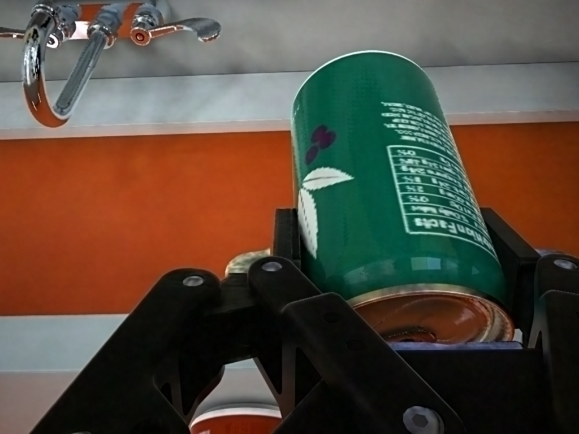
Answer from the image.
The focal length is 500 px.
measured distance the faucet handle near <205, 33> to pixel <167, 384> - 49.9 cm
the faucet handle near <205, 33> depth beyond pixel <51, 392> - 31.2 cm
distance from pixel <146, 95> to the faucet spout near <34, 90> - 24.7 cm
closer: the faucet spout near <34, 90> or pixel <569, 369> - pixel <569, 369>
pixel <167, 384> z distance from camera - 9.6 cm
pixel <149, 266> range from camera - 49.2 cm
